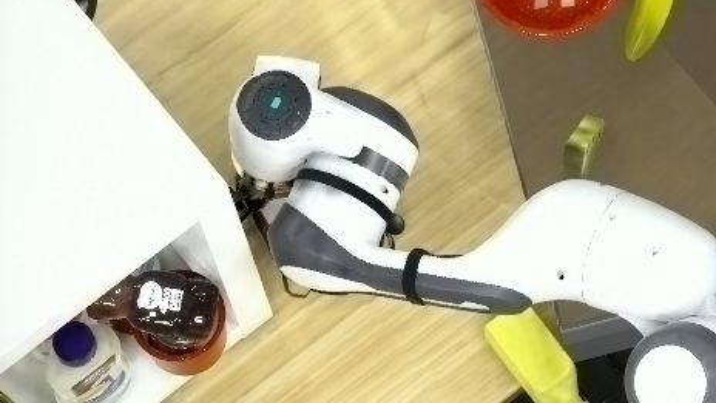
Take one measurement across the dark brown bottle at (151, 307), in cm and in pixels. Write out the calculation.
Physical span: about 6.2 cm
Opposite edges: (147, 333), (159, 270)
Apparent span = sqrt((159 - 147)^2 + (333 - 270)^2) = 64 px
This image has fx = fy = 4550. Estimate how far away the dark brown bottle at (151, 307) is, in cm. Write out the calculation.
Distance = focal length * physical span / apparent span = 4550 * 6.2 / 64 = 440.8 cm
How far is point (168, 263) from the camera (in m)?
4.497
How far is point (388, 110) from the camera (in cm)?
427.2
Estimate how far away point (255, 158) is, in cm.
426.0
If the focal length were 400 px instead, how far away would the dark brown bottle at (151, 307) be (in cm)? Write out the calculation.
Distance = focal length * physical span / apparent span = 400 * 6.2 / 64 = 38.8 cm
